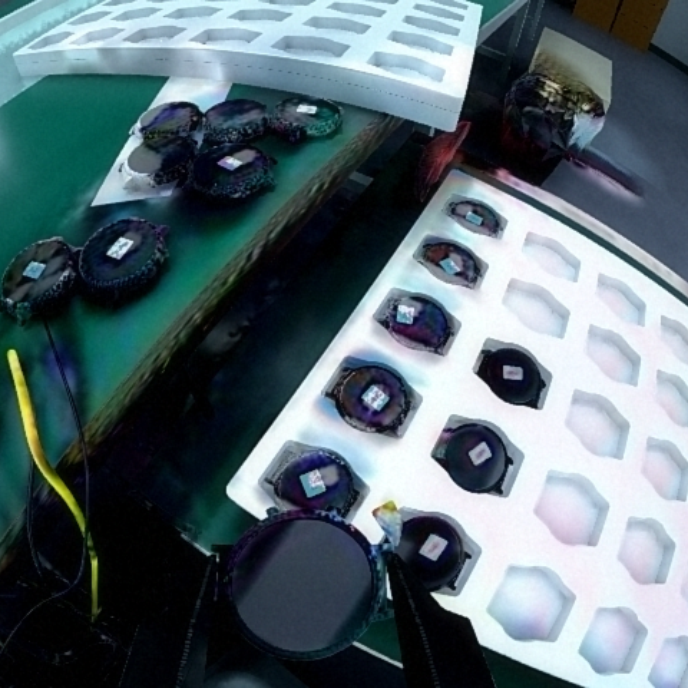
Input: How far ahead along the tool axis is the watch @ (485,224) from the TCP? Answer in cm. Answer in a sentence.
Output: The fingertips would draw even with the watch @ (485,224) after a forward move of 25.3 cm.
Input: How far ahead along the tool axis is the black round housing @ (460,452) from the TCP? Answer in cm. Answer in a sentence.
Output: The fingertips would draw even with the black round housing @ (460,452) after a forward move of 11.6 cm.
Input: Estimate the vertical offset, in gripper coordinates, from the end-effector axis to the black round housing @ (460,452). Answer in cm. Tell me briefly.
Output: Move the gripper 3.6 cm down.
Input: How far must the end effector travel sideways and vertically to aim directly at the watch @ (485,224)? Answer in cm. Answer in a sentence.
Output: The alignment correction needed for the watch @ (485,224) in the gripper frame is 16.4 cm right and 9.9 cm up.
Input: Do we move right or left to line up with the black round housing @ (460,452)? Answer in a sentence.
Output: For alignment with the black round housing @ (460,452), the direction of travel is right.
